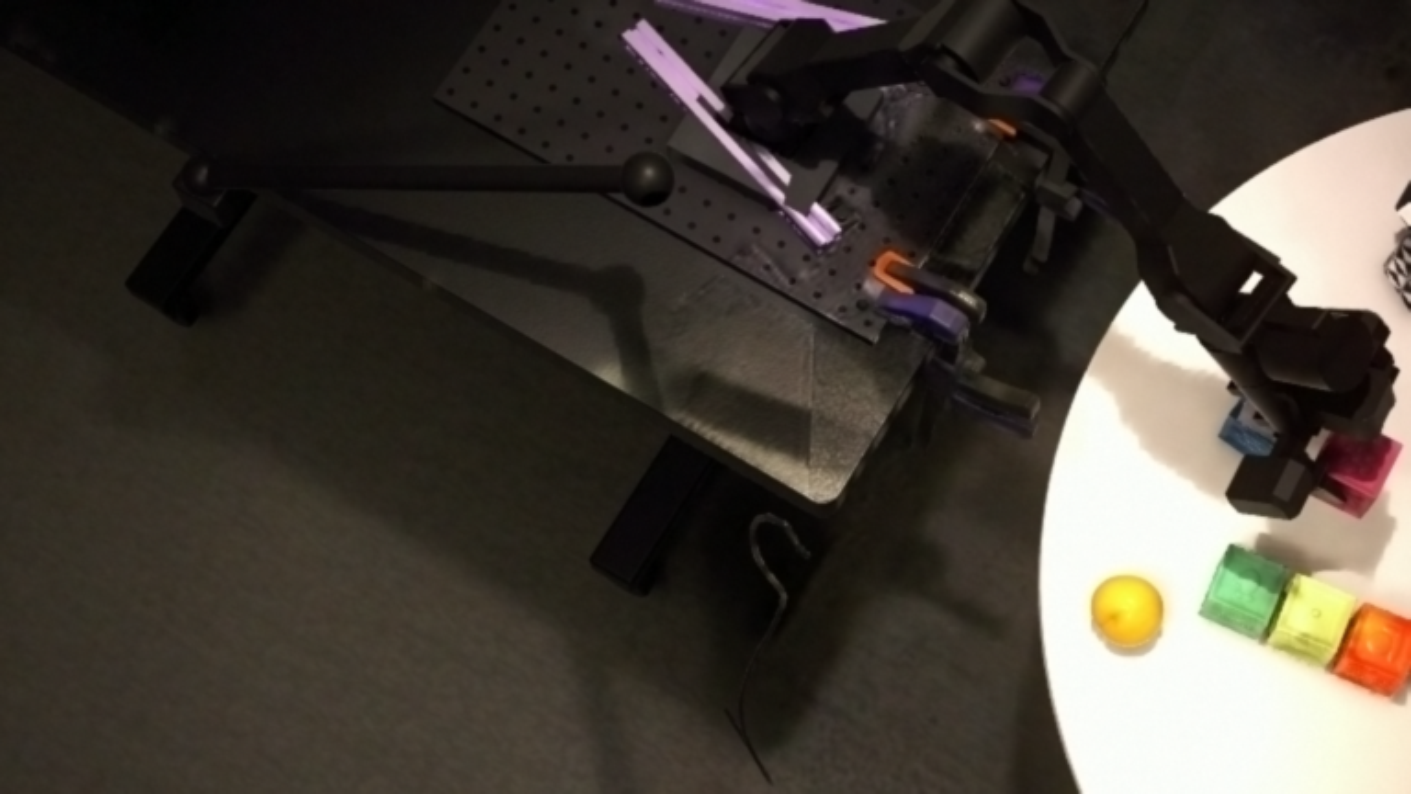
Measure the width of the green block seen at column 1239, row 590 from the image. Use metres. Answer: 0.06m
How wide does the yellow fruit measure (metres)? Answer: 0.06m
